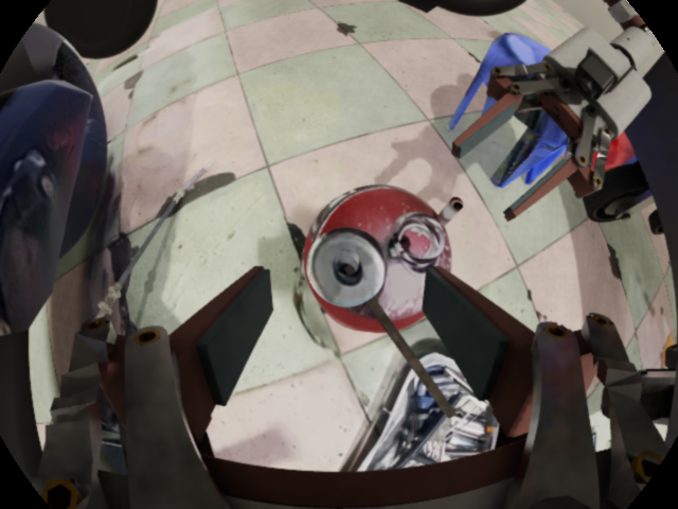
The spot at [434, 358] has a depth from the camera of 0.277 m.
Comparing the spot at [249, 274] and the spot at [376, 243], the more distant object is the spot at [376, 243].
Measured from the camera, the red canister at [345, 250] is 0.136 m away.
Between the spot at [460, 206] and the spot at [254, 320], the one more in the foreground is the spot at [254, 320].
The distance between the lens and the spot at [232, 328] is 0.066 m.
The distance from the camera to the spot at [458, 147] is 0.153 m.
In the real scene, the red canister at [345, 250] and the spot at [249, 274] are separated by 0.055 m, point to point.
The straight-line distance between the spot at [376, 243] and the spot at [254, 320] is 0.076 m.
